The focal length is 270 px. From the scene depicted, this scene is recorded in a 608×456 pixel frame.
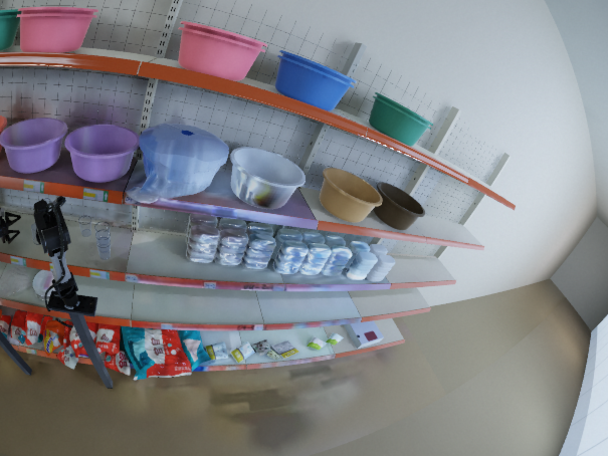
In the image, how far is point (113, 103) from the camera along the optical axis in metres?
0.848

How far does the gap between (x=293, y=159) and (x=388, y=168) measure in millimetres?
595

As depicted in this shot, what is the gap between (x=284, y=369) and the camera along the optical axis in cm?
193.5

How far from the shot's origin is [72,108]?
77.7cm

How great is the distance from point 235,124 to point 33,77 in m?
0.978

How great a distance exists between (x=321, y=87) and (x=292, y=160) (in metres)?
0.546

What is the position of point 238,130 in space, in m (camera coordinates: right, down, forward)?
(-0.288, -0.431, 1.130)

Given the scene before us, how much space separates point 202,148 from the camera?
84.3 cm

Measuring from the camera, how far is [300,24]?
0.903 metres

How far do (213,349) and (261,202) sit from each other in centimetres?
126.6

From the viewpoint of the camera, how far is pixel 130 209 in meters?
1.180

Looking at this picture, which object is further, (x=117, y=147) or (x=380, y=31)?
(x=380, y=31)

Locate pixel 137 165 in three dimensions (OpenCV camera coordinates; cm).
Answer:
(-67.1, -25.0, 93.9)

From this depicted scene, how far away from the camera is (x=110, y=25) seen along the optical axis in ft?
2.117

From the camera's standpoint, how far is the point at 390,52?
3.545 feet

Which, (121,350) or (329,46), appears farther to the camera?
(121,350)

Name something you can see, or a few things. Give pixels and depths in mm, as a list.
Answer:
- purple basin (112, 160): 728 mm
